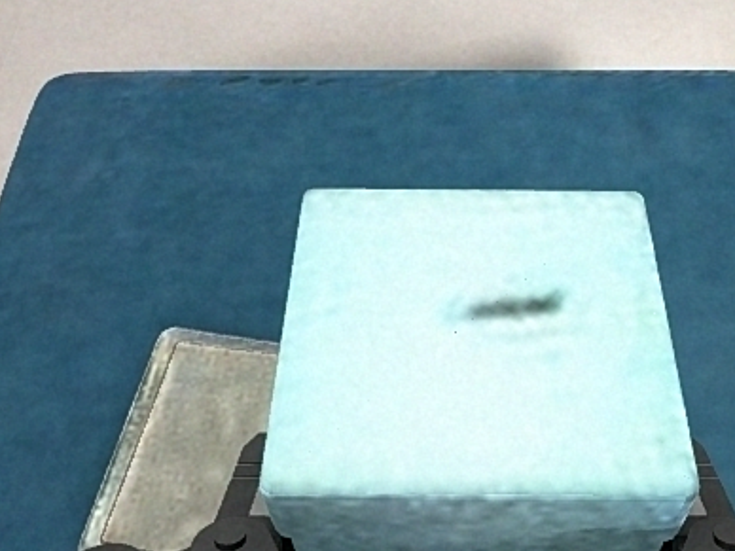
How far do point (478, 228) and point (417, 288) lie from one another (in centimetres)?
1.9

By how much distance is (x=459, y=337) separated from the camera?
0.145 meters

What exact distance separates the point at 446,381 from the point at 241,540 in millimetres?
41

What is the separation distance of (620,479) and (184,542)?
0.783 feet

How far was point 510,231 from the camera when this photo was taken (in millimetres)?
161

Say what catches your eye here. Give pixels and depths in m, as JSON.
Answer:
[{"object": "light blue cube", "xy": [417, 362], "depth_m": 0.142}]

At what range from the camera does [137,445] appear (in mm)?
348

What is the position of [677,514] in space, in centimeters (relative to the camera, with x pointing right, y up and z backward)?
(4.9, -3.8, -12.7)

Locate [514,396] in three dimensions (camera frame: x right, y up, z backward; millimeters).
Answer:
(24, -20, -136)

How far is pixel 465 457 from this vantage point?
129 mm

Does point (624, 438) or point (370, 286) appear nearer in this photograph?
point (624, 438)

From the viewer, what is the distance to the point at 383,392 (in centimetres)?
13.9

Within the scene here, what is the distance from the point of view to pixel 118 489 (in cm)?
34.0

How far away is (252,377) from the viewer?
359mm

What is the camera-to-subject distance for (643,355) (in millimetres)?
139

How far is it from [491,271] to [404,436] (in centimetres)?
3.8

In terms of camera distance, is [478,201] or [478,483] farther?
[478,201]

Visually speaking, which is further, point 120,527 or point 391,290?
point 120,527
